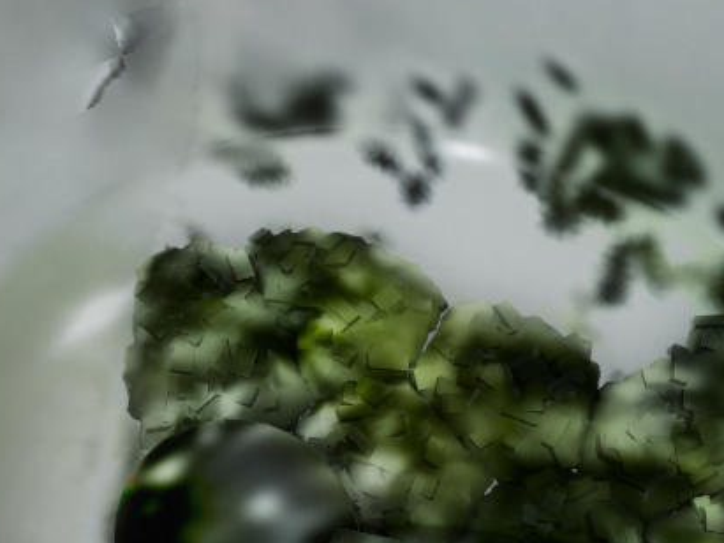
estimated depth of the point at (2, 131): 0.14 m
the point at (629, 401) distance from viewpoint: 0.14 m
the point at (243, 201) depth (from camera): 0.16 m
camera-to-point at (131, 432) distance: 0.14 m
depth at the point at (305, 506): 0.12 m
